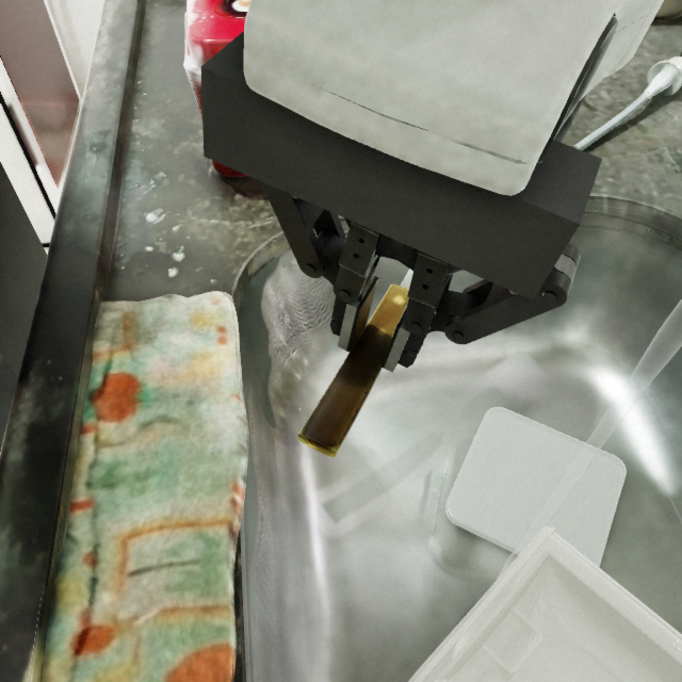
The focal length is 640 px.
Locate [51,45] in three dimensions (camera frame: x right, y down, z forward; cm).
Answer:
(-79.6, -81.4, 176.9)

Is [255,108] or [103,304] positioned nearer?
[255,108]

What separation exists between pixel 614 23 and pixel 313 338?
1.285ft

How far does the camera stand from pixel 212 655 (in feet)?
0.838

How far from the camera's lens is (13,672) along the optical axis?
24.3 cm

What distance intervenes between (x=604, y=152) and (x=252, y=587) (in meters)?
0.386

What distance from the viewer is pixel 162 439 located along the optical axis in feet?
1.038

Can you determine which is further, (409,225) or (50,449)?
(50,449)

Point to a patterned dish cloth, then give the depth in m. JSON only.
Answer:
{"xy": [157, 595], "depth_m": 0.269}

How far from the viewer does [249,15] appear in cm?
12.3

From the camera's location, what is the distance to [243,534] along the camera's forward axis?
1.008ft

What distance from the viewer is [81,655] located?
25.3cm

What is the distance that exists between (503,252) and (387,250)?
11.2 cm

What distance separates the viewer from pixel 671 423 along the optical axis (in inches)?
18.52

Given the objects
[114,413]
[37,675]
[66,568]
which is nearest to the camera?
[37,675]

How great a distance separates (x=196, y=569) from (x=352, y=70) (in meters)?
0.226

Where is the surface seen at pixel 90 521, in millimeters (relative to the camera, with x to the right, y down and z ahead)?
(-113, 81, 289)

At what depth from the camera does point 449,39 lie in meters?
0.118
